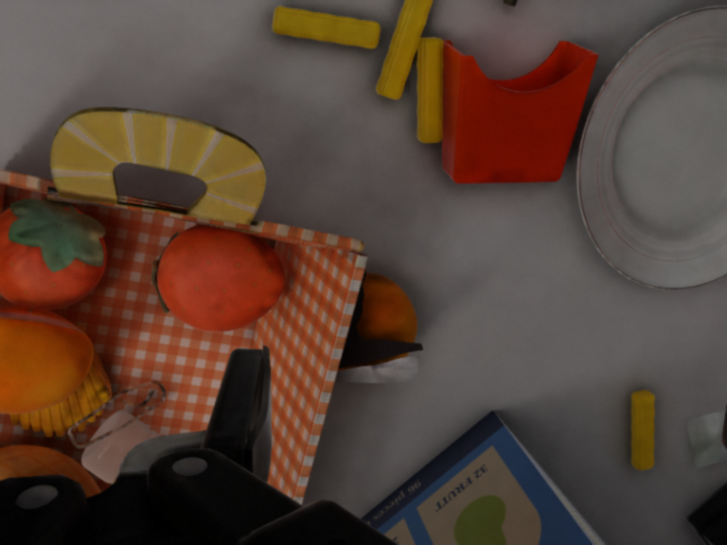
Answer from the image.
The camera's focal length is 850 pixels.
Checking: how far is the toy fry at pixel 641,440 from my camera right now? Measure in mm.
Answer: 535
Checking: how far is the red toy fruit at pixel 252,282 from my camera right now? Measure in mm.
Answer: 390
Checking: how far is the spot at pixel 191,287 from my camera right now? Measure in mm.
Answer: 387
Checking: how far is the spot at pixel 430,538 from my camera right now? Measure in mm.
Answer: 467
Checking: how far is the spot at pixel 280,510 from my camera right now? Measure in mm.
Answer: 101
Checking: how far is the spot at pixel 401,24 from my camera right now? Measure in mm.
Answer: 423
